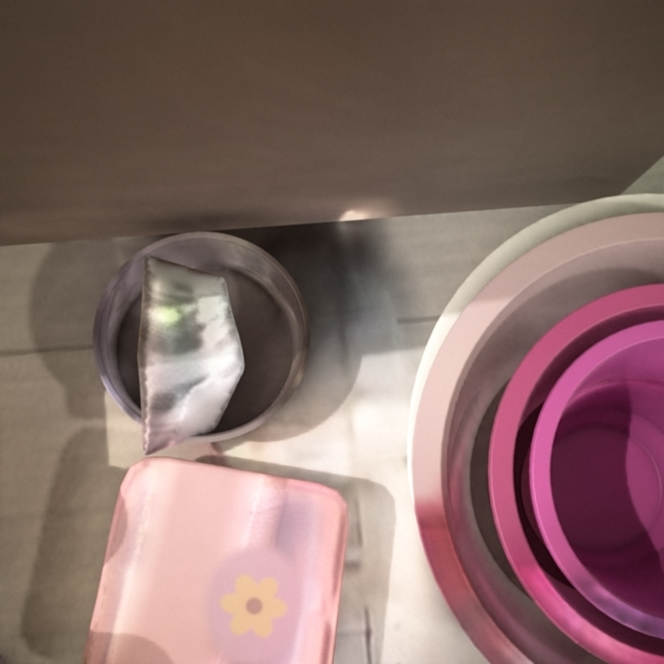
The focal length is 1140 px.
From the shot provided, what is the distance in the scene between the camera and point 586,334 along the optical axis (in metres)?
0.629

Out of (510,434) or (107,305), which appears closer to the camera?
(510,434)

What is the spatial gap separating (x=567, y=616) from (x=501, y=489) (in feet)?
0.238

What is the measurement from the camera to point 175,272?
67.8 centimetres

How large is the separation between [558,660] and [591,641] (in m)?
0.048

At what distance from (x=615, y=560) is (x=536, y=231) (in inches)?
8.93

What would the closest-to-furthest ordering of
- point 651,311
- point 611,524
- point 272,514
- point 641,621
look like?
point 641,621 < point 651,311 < point 272,514 < point 611,524

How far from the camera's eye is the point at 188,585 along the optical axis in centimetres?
67.5

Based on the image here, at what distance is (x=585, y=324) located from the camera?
619 millimetres

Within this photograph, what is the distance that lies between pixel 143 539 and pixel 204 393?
94 millimetres

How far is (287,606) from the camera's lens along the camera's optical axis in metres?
0.677

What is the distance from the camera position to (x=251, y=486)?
68.9 centimetres

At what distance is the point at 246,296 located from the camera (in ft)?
2.500

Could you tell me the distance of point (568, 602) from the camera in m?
0.621

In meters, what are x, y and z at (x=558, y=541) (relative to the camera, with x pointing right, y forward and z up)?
(0.117, 0.590, -0.109)

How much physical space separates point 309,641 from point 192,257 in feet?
0.834

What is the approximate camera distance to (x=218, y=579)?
67.8cm

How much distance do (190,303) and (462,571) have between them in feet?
0.731

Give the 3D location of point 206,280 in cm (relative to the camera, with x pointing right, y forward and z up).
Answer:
(-7.5, 67.9, 3.0)

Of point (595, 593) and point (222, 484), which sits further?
point (222, 484)

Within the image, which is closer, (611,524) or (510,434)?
(510,434)

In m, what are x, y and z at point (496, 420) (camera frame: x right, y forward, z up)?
(0.087, 0.605, -0.047)

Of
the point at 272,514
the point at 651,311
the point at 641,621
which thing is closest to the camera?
the point at 641,621
